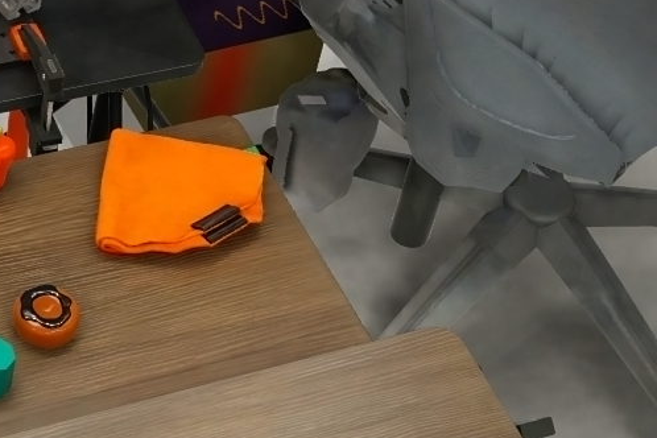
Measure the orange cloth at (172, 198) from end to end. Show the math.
Physical span: about 15.3 cm
Opposite edges: (100, 190), (262, 210)
Span in pixels = sqrt((262 - 100)^2 + (210 - 190)^2) = 163 px
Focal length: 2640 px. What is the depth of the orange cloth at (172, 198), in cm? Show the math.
Depth = focal length * physical span / span in pixels = 2640 * 15.3 / 163 = 247.8 cm
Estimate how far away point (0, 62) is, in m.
2.579
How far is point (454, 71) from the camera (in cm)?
286.4
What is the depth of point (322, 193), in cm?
332.5
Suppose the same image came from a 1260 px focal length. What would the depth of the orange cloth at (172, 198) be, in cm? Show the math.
Depth = focal length * physical span / span in pixels = 1260 * 15.3 / 163 = 118.3 cm
